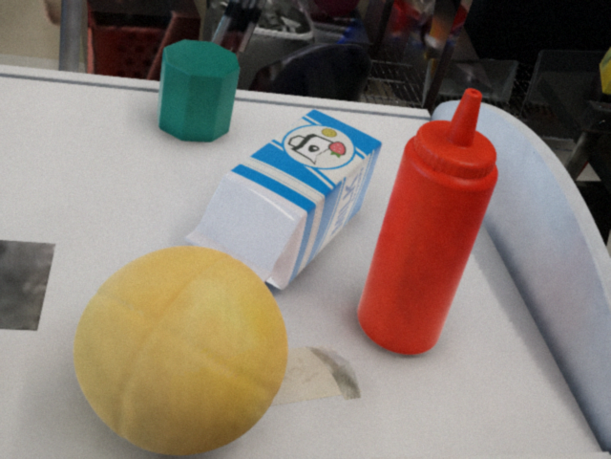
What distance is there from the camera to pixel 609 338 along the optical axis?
29.0 centimetres

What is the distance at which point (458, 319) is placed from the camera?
1.070ft

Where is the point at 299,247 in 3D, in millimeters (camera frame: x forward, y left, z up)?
(303, 3, -7)

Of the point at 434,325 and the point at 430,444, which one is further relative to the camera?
the point at 434,325

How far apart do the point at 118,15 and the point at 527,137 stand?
1.63 meters

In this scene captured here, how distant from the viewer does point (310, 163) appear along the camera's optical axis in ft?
1.04

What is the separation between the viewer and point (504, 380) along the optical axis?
30.4 centimetres

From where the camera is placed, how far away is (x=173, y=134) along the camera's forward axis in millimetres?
385

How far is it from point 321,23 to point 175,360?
2.10 m

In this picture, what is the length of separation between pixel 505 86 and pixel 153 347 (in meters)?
2.05

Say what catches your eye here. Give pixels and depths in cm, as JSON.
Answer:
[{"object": "green block", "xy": [197, 66], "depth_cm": 36.8}, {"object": "yellow ball", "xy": [177, 328], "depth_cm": 20.8}, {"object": "red squeeze bottle", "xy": [431, 174], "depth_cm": 25.3}]

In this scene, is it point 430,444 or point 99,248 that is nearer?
point 430,444

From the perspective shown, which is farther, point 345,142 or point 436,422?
point 345,142

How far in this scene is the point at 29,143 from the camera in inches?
14.06

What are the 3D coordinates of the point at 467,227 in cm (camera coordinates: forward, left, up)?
(26.4, -5.7, 0.1)

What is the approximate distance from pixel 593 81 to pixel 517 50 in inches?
64.60

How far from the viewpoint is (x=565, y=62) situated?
2.28m

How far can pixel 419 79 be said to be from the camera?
2193mm
